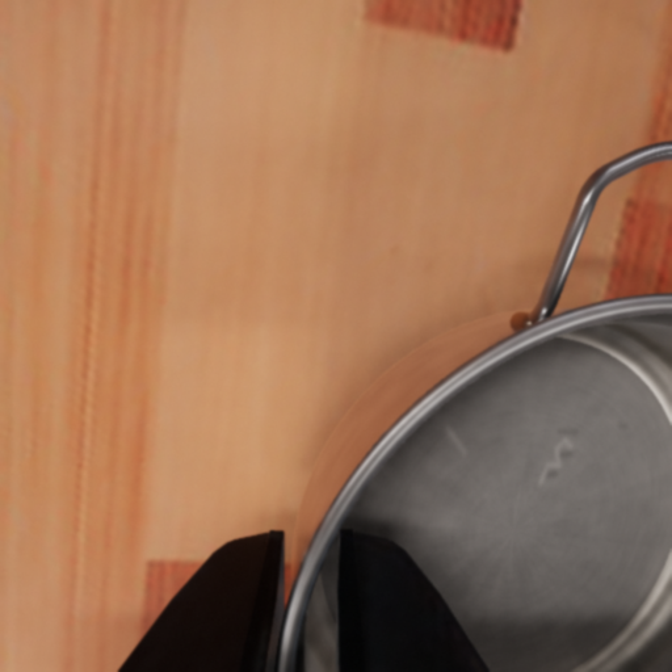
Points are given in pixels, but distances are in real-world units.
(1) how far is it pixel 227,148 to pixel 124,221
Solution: Approximately 0.9 inches
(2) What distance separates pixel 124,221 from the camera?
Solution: Approximately 3.6 inches
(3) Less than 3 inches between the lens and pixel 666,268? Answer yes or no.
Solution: No
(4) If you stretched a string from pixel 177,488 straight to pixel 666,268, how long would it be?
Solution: Approximately 4.5 inches
